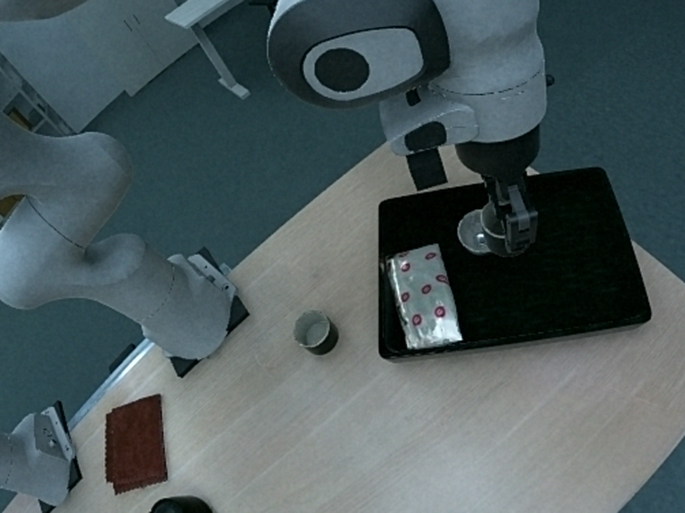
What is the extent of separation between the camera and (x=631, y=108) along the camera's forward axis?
174.6cm

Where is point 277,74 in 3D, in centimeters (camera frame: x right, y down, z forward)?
(-4.3, -11.6, 25.3)

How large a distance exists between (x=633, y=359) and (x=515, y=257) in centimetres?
22.7

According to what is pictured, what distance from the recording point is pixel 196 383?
682 millimetres

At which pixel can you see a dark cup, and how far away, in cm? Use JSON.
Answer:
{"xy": [316, 332], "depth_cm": 64.3}

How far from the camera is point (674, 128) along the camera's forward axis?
159.6 cm

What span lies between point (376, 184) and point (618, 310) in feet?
1.515

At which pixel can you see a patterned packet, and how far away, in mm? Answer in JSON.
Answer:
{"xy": [411, 276], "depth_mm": 585}

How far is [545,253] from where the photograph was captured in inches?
22.61

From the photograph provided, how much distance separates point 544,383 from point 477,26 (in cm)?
44.7

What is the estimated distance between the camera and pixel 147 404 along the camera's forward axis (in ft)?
2.260

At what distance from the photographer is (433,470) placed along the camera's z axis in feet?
1.592

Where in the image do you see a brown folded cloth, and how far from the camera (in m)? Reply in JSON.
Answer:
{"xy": [128, 455], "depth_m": 0.649}

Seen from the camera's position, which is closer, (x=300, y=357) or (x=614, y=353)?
(x=614, y=353)

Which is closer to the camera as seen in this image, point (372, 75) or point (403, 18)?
point (403, 18)

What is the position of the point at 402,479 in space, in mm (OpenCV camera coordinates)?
(73, 287, 492)

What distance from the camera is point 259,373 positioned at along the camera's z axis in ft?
2.128

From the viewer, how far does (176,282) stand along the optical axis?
2.015 ft

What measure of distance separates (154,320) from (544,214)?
617 mm

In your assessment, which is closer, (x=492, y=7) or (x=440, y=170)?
(x=492, y=7)
